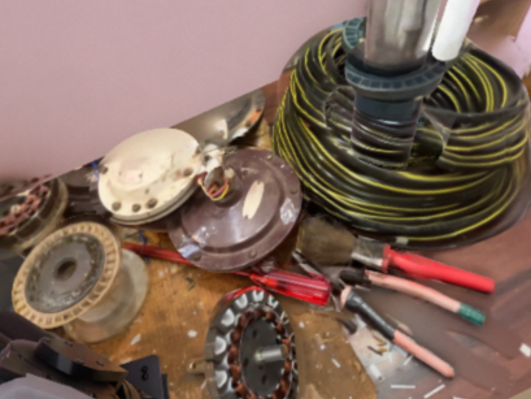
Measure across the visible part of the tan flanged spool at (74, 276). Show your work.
Real span ≈ 15.3 cm
Edges: (32, 250), (137, 317)
Span in the image = √((137 - 32)² + (317 - 250)²) = 125 px
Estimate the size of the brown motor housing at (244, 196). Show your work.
Real span ≈ 18.7 cm
Edges: (205, 270), (269, 152)
Span in the image = √((269 - 205)² + (270 - 152)²) = 134 px
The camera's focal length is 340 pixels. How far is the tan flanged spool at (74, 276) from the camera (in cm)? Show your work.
Depth = focal length × real span / span in the image = 340 × 15.3 / 125 = 41.6 cm
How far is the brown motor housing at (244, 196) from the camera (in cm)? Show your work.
Depth = focal length × real span / span in the image = 340 × 18.7 / 134 = 47.4 cm
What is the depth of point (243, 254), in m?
0.410
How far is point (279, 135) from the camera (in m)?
0.540
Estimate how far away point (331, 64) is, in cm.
55.5
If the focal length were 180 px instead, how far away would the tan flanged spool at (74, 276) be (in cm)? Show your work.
Depth = focal length × real span / span in the image = 180 × 15.3 / 125 = 22.0 cm
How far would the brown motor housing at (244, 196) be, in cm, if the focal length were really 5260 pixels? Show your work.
Depth = focal length × real span / span in the image = 5260 × 18.7 / 134 = 734.0 cm
